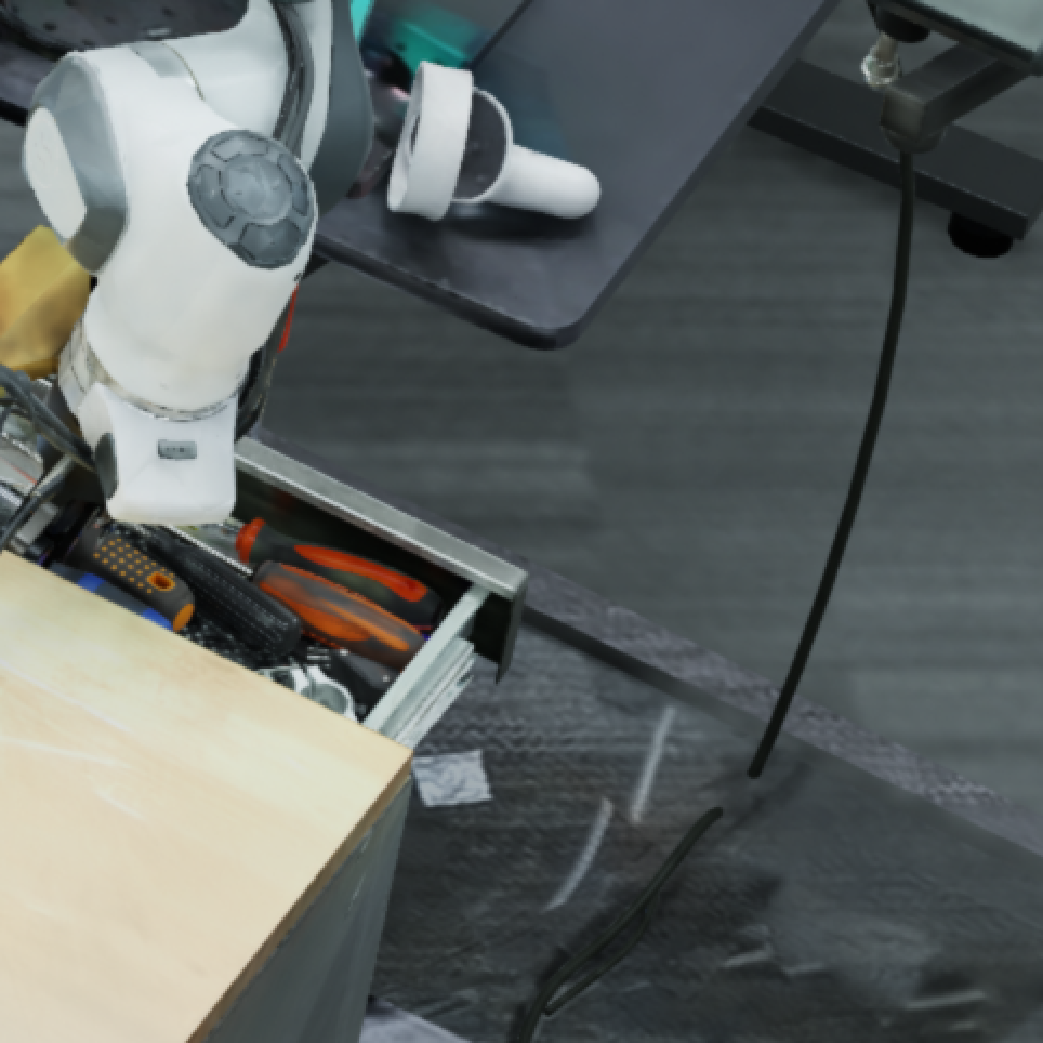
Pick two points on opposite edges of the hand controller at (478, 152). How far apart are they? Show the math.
Physical span ≈ 11.6 cm
Opposite edges: (400, 134), (597, 180)
Span in pixels = √((597 - 400)² + (180 - 134)²) = 202 px
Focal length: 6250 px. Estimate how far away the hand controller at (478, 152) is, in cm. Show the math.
Distance from the camera = focal length · physical span / span in pixels = 6250 · 11.6 / 202 = 358.9 cm
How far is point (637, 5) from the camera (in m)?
3.679
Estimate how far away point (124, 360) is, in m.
3.145
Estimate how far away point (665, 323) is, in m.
4.671
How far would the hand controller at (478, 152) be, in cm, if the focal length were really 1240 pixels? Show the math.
Distance from the camera = focal length · physical span / span in pixels = 1240 · 11.6 / 202 = 71.2 cm
